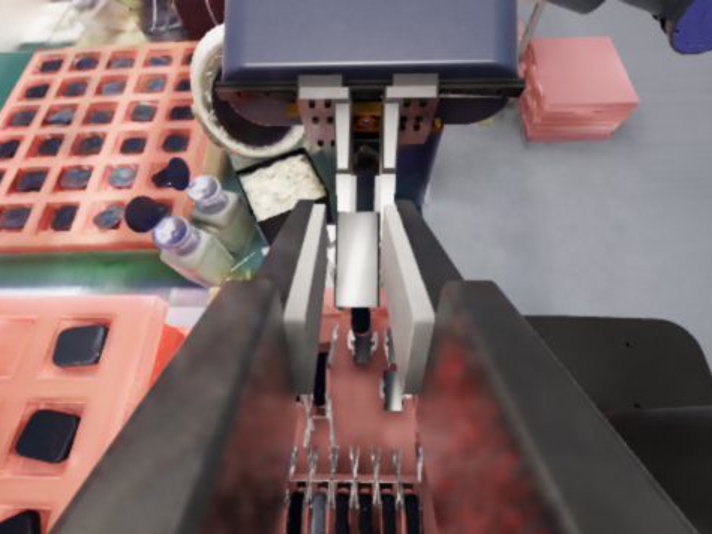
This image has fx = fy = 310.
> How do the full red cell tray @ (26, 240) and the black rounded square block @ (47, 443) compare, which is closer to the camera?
the black rounded square block
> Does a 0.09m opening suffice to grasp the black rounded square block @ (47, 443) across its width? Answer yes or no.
yes
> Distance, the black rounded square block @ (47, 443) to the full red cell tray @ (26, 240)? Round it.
35cm
